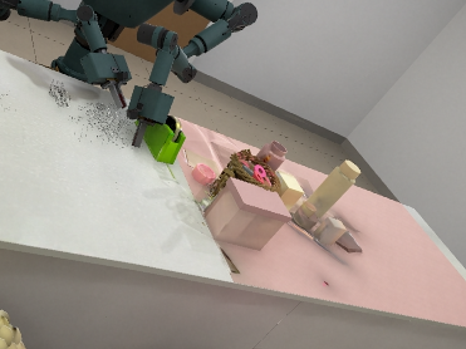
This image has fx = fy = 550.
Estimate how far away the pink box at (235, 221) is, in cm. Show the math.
True span ≈ 17.9 cm
Opposite edges: (209, 205), (267, 242)
Apparent span = √((267 − 209)² + (242 − 205)²) = 69 px
Distance = focal length × true span / apparent span = 550 × 17.9 / 69 = 142.7 cm
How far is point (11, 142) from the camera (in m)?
1.169
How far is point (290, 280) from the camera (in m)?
1.386
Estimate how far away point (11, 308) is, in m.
1.092
